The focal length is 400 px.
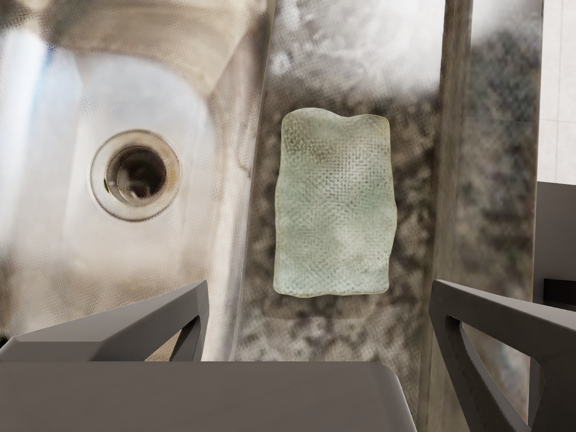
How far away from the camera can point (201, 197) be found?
400 millimetres

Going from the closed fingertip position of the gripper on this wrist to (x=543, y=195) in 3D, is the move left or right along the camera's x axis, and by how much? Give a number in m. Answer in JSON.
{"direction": "right", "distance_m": 0.601}

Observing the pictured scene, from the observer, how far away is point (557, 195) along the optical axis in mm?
948

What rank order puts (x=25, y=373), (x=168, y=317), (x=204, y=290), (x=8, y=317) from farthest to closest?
(x=8, y=317)
(x=204, y=290)
(x=168, y=317)
(x=25, y=373)

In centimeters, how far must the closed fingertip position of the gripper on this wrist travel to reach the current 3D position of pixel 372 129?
11.4

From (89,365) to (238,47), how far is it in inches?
15.81

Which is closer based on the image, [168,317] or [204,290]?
[168,317]

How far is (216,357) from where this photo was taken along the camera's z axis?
0.366 metres

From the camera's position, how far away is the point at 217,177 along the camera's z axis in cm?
40.1

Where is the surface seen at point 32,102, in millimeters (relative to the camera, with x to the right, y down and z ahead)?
(-263, -117, 408)

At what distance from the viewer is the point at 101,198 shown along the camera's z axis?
1.345ft

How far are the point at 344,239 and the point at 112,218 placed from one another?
0.286 meters

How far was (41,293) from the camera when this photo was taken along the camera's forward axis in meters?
0.393

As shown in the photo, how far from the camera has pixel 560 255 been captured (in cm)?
93.3

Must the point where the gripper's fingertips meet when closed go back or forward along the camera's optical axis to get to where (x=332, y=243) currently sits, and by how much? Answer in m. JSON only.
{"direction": "forward", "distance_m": 0.069}

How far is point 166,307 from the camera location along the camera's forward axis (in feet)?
0.330

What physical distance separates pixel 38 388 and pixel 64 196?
393 mm

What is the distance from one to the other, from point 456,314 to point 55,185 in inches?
16.05

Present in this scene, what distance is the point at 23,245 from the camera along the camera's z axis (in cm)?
39.6

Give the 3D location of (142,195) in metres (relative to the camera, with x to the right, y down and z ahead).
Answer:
(-0.159, -0.022, 0.433)

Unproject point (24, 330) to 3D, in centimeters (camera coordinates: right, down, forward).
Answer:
(-25.8, 11.2, 38.7)

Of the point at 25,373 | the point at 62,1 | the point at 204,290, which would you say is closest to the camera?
the point at 25,373

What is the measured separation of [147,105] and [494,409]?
0.406m

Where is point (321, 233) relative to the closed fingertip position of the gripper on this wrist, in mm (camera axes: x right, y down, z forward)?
(6, -20, 70)

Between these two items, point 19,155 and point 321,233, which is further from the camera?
point 19,155

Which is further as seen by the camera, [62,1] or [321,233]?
[62,1]

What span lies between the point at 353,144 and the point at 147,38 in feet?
1.015
